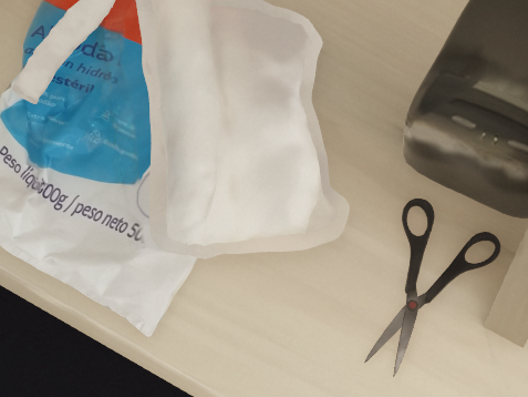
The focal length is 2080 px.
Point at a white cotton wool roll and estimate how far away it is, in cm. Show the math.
Pixel: (209, 173)
Edge pixels: (149, 113), (312, 102)
Size in the image = sqrt((312 - 149)^2 + (113 - 102)^2) = 163 px
True size: about 14.4 cm
Depth = focal length * true size / size in the image = 2080 * 14.4 / 163 = 183.8 cm
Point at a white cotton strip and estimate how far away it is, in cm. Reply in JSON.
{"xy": [100, 6], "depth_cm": 186.7}
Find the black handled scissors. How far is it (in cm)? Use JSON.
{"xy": [417, 245], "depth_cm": 186.7}
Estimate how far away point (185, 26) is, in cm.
183.8
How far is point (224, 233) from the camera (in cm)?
180.0
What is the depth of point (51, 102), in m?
1.844
